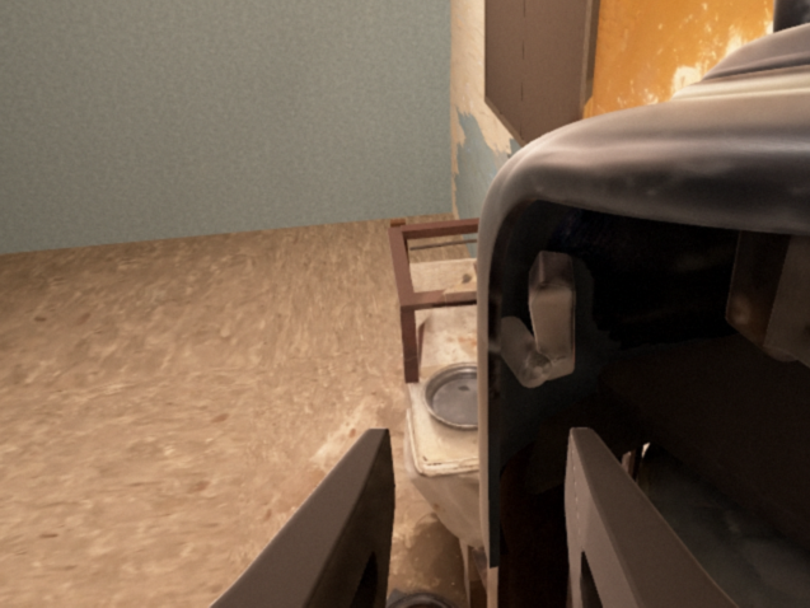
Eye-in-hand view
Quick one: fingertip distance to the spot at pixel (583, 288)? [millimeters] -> 53 mm
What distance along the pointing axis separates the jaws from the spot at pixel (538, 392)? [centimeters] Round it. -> 4 cm
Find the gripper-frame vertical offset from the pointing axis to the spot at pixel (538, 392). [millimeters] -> 25 mm down
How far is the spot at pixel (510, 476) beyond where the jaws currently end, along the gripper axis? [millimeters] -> 35 mm
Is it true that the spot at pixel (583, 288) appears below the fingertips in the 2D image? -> No
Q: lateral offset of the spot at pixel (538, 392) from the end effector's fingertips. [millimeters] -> 12 mm right
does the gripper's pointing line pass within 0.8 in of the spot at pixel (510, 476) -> No
